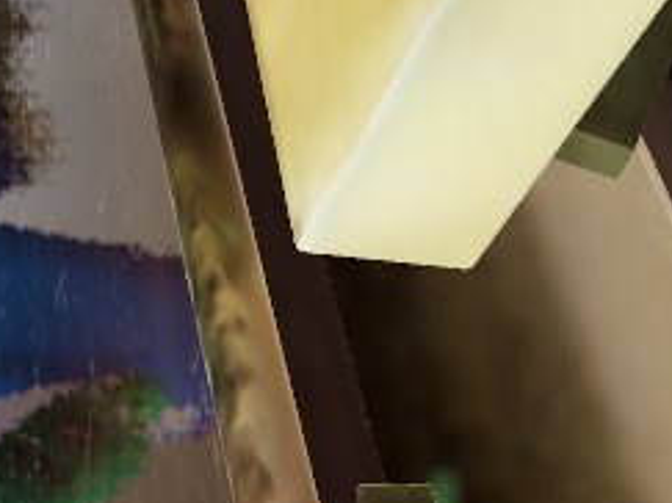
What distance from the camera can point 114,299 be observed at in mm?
440

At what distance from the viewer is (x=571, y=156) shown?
26.9 cm

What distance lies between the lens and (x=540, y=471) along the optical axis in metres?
0.473

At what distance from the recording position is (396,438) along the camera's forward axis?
1.799 ft

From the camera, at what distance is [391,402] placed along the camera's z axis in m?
0.555

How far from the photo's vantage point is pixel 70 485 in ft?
1.493

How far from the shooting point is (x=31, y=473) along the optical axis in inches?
19.25

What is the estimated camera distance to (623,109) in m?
0.273
